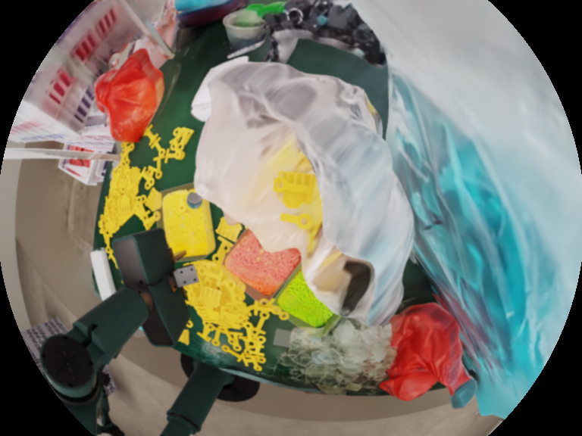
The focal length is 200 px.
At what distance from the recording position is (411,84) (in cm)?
17.8

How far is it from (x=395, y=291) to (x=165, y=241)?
13.62 inches

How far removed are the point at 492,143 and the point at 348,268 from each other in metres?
0.246

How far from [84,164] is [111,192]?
1090mm

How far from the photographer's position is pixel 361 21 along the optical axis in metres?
0.227

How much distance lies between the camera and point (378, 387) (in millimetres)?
365

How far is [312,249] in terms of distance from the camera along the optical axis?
0.848ft

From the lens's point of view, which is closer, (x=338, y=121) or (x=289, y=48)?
(x=338, y=121)

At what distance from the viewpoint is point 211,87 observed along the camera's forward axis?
22.7 cm

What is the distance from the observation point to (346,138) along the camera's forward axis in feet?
0.653

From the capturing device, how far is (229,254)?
0.359 meters

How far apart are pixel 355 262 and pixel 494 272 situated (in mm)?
200

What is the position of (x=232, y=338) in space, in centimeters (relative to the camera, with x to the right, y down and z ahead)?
(-12.7, 26.2, 37.3)

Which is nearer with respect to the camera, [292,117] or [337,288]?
[292,117]

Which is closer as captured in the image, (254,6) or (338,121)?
(338,121)

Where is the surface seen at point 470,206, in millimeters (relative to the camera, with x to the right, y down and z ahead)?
(149, -10, 122)

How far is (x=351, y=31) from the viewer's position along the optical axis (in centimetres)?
24.9
